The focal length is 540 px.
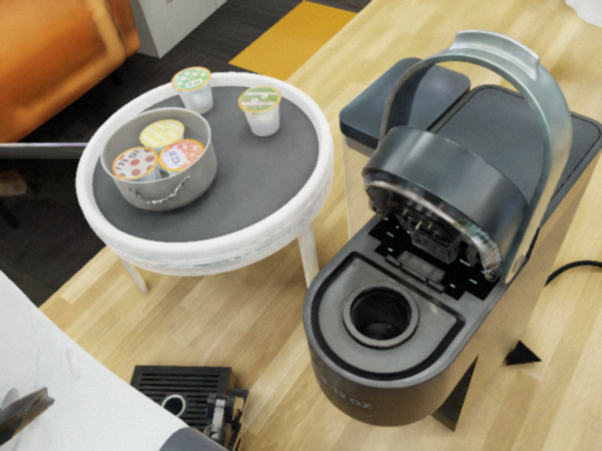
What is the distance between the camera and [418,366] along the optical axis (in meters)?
0.367

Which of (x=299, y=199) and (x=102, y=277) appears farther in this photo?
(x=102, y=277)

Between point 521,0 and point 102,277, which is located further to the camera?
point 521,0

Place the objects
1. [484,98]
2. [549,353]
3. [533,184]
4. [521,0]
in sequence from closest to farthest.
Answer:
[533,184] < [484,98] < [549,353] < [521,0]

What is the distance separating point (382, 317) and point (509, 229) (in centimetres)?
13.6

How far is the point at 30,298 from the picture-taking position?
1705 mm

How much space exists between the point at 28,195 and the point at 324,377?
193.4 centimetres

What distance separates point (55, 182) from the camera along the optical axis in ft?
6.701

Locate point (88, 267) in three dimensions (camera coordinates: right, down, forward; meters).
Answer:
(-0.317, 0.063, 0.801)

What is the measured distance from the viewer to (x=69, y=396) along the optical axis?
15.6 centimetres

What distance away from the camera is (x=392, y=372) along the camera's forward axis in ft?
1.190

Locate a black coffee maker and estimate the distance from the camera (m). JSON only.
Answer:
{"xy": [466, 212], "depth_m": 0.313}

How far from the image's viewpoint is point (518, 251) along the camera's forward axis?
1.176ft

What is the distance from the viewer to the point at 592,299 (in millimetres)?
676

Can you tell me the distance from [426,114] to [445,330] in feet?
0.639

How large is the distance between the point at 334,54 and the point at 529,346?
689 mm

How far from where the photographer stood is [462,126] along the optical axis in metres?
0.454

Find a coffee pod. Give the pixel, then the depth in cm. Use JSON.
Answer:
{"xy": [267, 119], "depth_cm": 63.0}

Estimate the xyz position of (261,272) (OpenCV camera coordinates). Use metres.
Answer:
(-0.057, 0.066, 0.760)
